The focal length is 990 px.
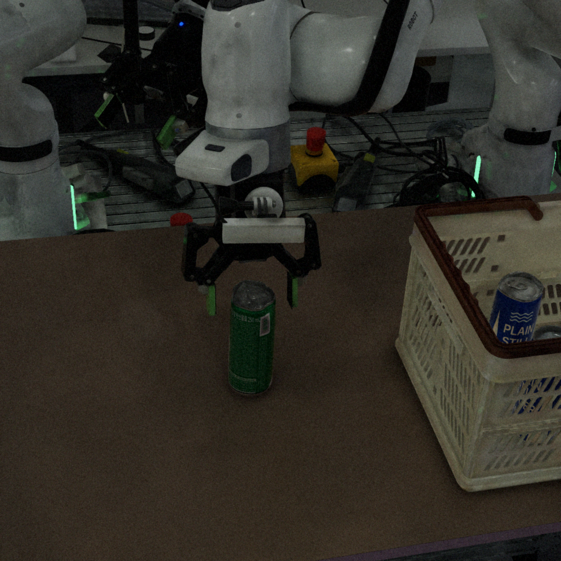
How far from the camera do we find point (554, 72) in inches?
62.19

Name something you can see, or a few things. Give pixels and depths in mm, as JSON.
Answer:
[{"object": "cream shopping basket", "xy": [480, 438], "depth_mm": 1007}, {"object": "emergency stop button", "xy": [312, 155], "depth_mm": 1728}, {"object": "green drink can", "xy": [259, 357], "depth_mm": 1119}]

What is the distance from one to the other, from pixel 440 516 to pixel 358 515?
8.6 cm

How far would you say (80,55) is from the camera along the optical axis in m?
1.89

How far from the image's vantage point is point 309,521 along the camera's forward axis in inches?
40.14

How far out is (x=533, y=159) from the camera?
164.1 cm

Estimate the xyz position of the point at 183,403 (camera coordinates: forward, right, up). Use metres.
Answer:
(1.146, -0.112, -0.143)

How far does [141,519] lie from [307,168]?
0.85m

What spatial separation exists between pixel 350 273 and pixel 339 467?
1.158 ft

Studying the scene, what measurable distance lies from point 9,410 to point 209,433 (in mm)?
230

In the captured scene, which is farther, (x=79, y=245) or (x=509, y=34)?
(x=509, y=34)

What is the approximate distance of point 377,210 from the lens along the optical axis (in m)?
1.49

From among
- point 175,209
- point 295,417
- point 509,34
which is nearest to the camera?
point 295,417

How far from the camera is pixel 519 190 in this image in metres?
1.67

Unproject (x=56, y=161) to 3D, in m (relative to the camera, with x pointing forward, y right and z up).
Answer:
(1.487, -0.338, 0.179)

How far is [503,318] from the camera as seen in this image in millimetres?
1128

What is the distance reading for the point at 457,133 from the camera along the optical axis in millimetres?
1935

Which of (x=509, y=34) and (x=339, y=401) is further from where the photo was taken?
(x=509, y=34)
